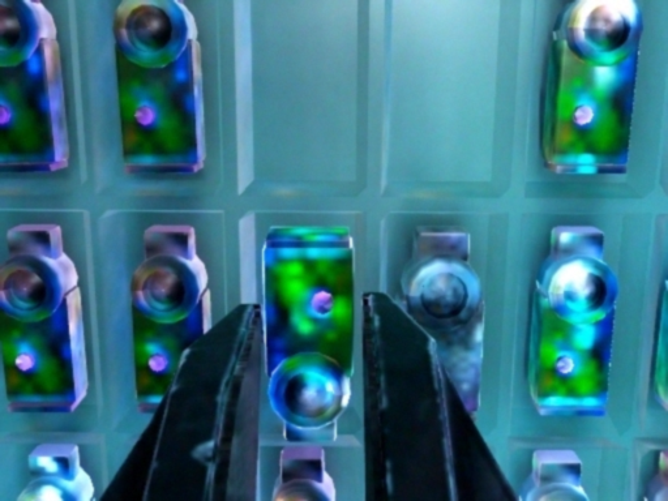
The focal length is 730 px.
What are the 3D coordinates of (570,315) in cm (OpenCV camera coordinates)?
(4.0, 1.1, 12.5)

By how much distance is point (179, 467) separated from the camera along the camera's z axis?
0.234ft

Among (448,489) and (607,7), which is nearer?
(448,489)

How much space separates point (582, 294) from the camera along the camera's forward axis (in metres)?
0.125

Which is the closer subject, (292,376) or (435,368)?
(435,368)

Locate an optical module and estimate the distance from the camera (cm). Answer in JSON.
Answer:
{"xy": [318, 315], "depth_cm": 10.5}

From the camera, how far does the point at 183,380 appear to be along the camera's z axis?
3.23 inches

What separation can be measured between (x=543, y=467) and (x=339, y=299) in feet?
0.195

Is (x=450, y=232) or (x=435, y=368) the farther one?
(x=450, y=232)

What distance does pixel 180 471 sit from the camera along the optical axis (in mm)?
71

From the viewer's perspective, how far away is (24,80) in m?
0.120

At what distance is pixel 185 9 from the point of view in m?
0.121

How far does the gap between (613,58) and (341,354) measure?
63mm

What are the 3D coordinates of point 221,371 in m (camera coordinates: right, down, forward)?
(-0.013, 0.014, 0.084)

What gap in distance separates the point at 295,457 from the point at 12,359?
0.054 m

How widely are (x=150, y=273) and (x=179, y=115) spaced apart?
27mm

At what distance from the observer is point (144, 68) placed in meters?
0.119

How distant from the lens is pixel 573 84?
11.9 cm
